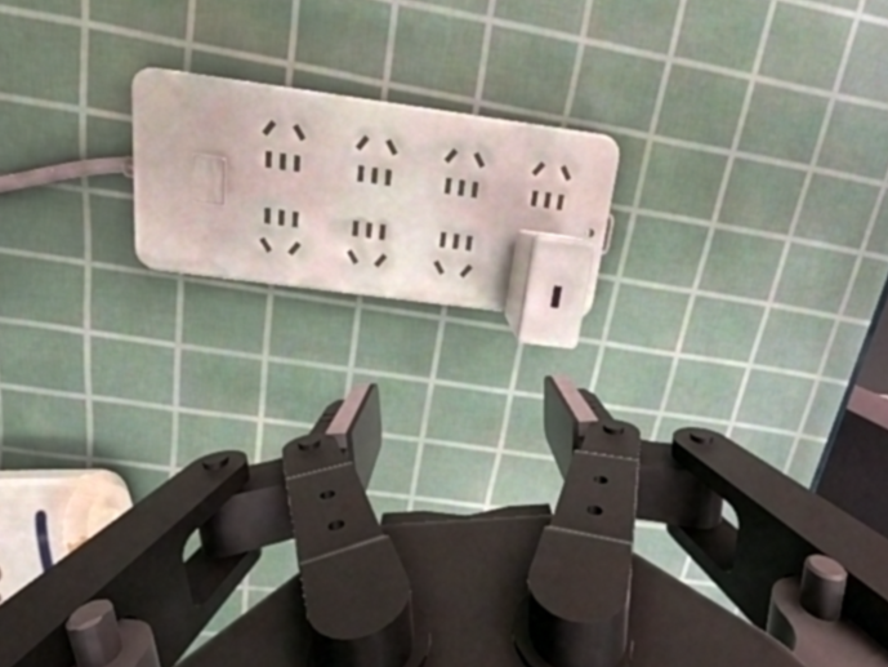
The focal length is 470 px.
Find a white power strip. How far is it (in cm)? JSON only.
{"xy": [248, 204], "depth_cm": 22.2}
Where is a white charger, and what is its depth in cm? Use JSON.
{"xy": [557, 310], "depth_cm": 19.0}
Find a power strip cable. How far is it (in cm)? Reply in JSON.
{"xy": [114, 163], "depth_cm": 22.7}
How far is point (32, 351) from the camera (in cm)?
26.0
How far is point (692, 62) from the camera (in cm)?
24.7
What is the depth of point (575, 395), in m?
0.135
